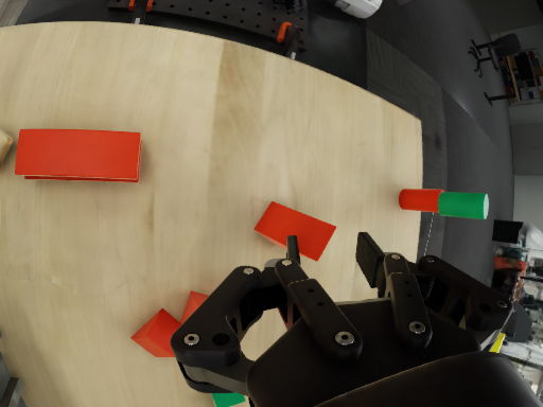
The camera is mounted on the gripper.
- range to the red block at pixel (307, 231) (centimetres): 18.6
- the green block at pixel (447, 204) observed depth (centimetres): 24.2
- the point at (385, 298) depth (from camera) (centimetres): 9.2
